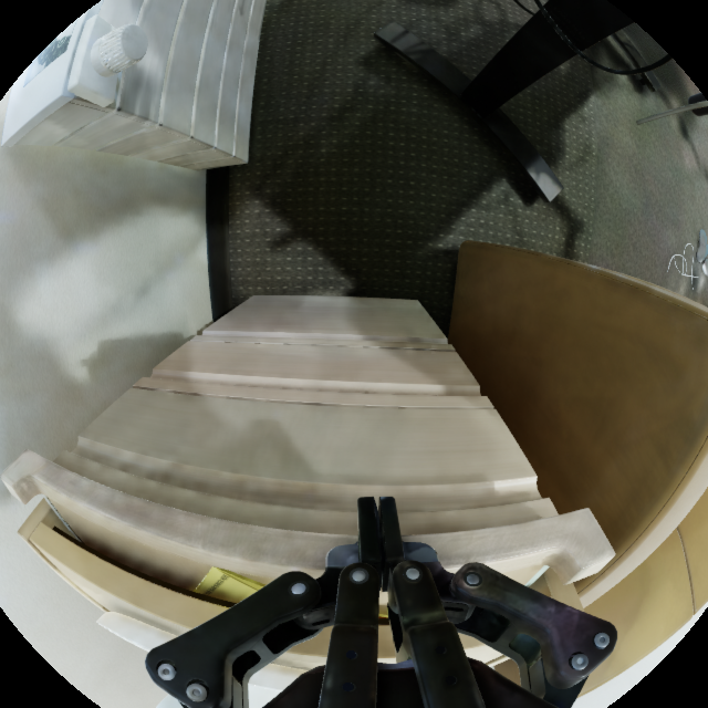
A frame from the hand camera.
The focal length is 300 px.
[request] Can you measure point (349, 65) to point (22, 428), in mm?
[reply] Around 937 mm, point to point.
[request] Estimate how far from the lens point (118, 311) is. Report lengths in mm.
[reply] Around 345 mm.
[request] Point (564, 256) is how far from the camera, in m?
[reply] Roughly 0.69 m from the viewpoint.
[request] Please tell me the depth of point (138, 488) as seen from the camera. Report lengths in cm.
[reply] About 15 cm.
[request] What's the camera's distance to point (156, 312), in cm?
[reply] Looks like 44 cm.
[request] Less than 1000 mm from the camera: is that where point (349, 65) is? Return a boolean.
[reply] True
